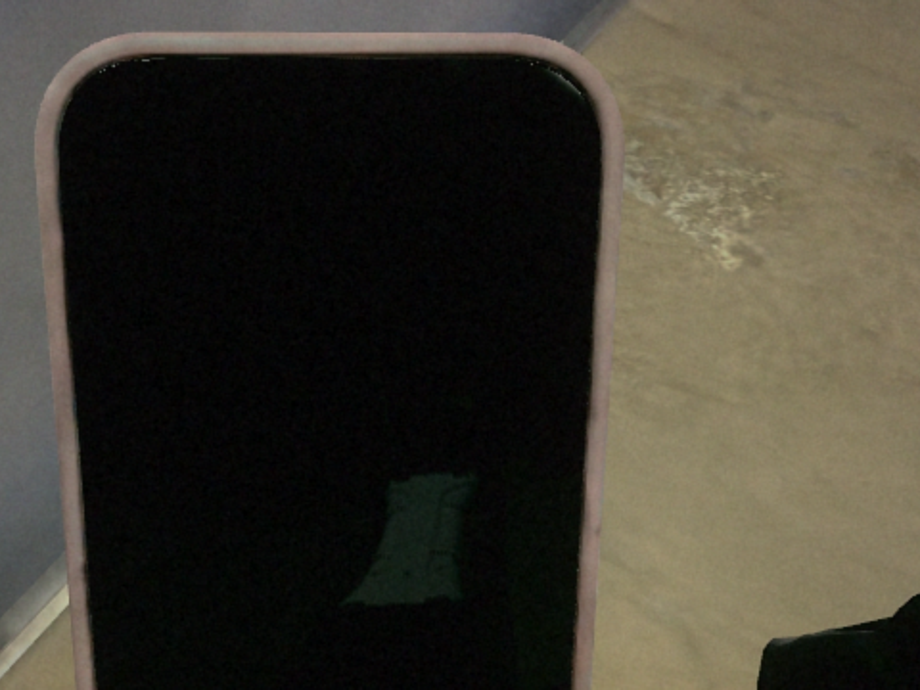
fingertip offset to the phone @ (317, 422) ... 0.1 cm right, 0.4 cm up and 3.7 cm forward
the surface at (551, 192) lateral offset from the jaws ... 3.1 cm right
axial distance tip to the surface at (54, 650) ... 13.0 cm
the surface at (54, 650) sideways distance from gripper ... 8.0 cm left
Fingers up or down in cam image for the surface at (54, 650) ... down
